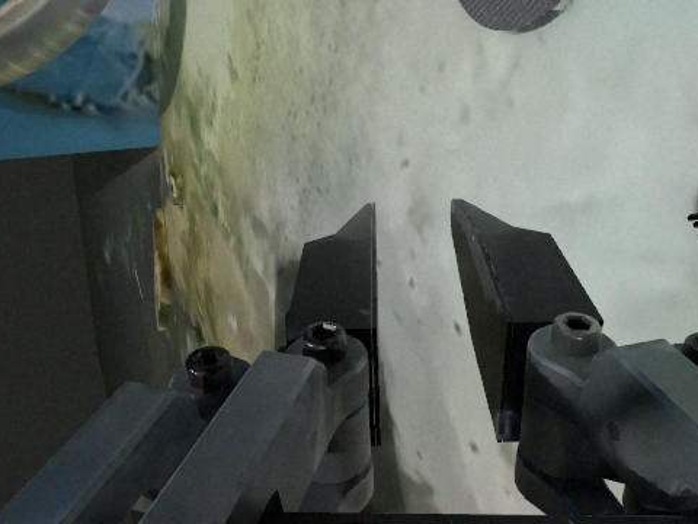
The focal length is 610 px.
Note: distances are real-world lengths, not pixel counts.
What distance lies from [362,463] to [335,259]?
0.106ft

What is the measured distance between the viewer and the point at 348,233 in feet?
0.348

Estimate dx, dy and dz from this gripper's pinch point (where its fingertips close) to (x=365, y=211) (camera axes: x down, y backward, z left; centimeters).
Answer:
(0.1, 1.3, 1.1)

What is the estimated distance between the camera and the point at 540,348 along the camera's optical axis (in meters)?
0.070

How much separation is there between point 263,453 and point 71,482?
0.049ft

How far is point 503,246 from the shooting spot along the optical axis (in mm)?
96

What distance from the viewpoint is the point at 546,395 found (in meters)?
0.070

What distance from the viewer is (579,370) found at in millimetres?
66

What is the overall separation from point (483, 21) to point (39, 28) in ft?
2.032

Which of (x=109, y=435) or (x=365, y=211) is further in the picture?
(x=365, y=211)

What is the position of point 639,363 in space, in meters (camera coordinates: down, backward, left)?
(0.009, -0.056, -0.026)

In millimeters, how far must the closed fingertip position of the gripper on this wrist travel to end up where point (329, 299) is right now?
56

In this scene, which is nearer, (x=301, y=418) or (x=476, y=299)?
(x=301, y=418)

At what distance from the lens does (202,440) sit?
50 mm

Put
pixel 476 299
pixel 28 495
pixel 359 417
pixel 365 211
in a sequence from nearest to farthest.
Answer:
1. pixel 28 495
2. pixel 359 417
3. pixel 476 299
4. pixel 365 211

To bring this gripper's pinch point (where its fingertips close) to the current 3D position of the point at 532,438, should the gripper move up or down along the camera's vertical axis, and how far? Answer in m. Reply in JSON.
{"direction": "down", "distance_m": 0.033}

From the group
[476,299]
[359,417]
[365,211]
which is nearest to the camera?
[359,417]

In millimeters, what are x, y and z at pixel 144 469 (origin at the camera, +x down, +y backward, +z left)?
(18, -52, 18)

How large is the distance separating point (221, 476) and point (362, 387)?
0.027 m

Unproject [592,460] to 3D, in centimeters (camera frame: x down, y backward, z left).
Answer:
(2.4, -7.3, -2.9)

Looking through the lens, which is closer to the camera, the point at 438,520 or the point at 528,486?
the point at 438,520

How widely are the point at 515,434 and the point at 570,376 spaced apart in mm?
23

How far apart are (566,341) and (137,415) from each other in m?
0.046

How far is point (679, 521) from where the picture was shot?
0.160 feet

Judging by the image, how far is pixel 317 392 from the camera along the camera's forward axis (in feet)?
0.198

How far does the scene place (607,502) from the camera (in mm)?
71

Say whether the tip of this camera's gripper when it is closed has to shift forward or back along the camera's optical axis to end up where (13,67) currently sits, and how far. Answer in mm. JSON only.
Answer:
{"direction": "forward", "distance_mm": 595}
